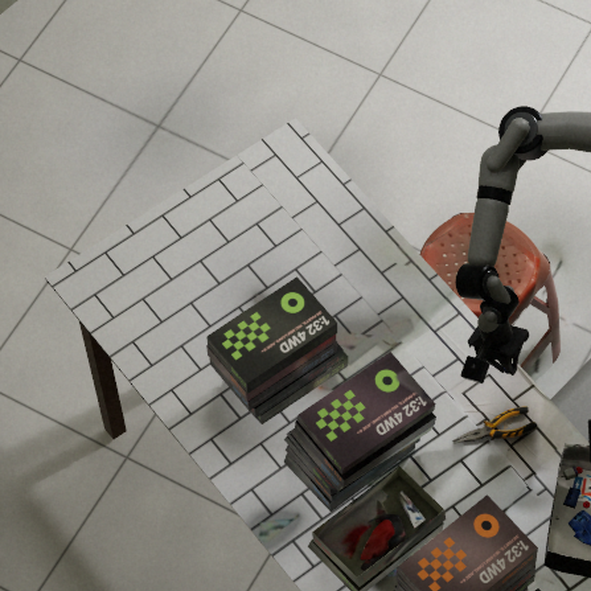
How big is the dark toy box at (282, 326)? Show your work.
True span ≈ 21.7 cm
Edge pixels: (224, 366), (319, 302)
Apparent span = √((319 − 224)² + (366 − 302)²) = 115 px
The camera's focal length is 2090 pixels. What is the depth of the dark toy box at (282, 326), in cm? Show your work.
Distance from the camera = focal length × true span ÷ apparent span = 2090 × 21.7 ÷ 115 = 394.4 cm
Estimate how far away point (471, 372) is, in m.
3.851
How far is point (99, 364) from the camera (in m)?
4.408
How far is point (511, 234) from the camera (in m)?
4.485
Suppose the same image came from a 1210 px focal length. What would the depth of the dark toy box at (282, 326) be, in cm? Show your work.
Distance from the camera = focal length × true span ÷ apparent span = 1210 × 21.7 ÷ 115 = 228.3 cm
